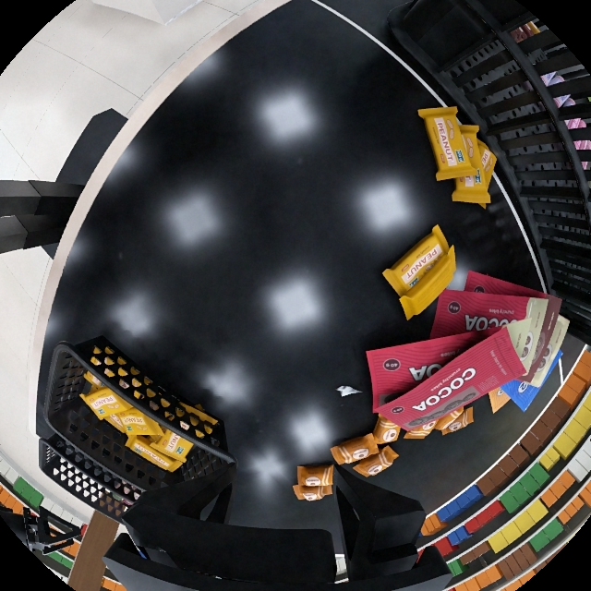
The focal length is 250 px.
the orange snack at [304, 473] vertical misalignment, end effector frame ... down 4.8 in
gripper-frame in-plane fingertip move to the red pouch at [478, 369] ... right 7.3 in, up 1.5 in
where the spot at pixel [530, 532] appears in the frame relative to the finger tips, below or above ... below
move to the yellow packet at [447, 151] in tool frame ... right 5.8 in, up 9.5 in, forward 1.8 in
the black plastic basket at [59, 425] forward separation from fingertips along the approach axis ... 1.9 in
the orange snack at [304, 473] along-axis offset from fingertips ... 5.9 in
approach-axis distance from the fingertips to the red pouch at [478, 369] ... 2.6 in
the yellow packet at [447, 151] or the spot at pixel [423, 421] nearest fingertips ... the spot at pixel [423, 421]
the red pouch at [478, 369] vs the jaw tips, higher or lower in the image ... higher
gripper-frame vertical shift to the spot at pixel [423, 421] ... down 1.5 in
